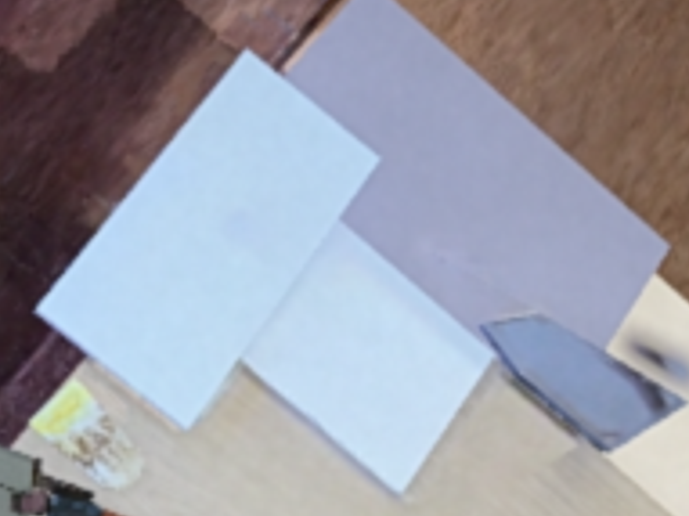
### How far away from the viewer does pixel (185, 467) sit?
It's roughly 213 cm from the lens.

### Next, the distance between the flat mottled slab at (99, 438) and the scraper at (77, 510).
Approximately 11 cm.

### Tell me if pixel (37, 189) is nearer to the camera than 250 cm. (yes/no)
no

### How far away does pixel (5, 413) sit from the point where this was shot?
Depth: 301 cm.

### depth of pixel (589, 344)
About 254 cm.

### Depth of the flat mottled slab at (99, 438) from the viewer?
It's about 208 cm away.

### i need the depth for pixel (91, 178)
Looks like 339 cm.

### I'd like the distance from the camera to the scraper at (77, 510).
It's 203 cm away.

